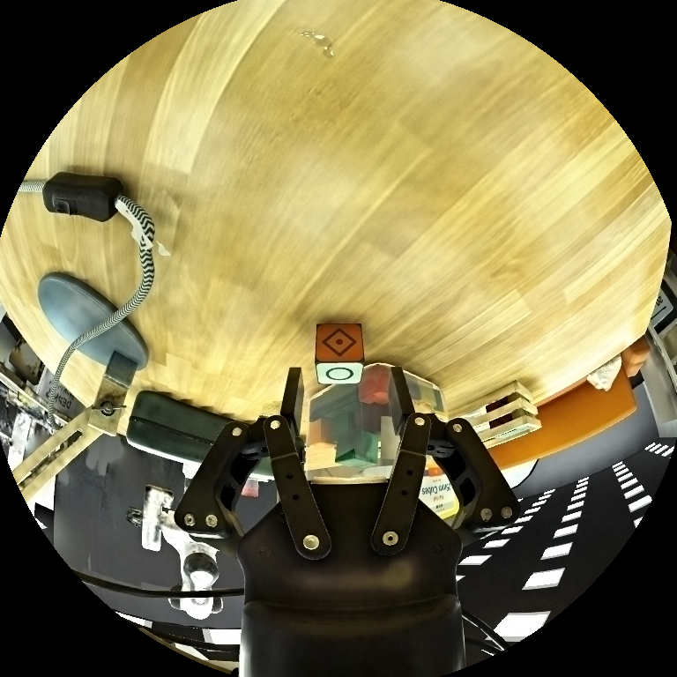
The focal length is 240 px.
Which is the more distant of the spot at (173, 307) and the spot at (239, 127)?
Answer: the spot at (173, 307)
How much distance separates the camera from the wooden box at (517, 407)? Roughly is fine.
Answer: around 0.23 m
Depth-wise, which is further back, the cube at (336, 355) or the spot at (427, 576)?
Answer: the cube at (336, 355)
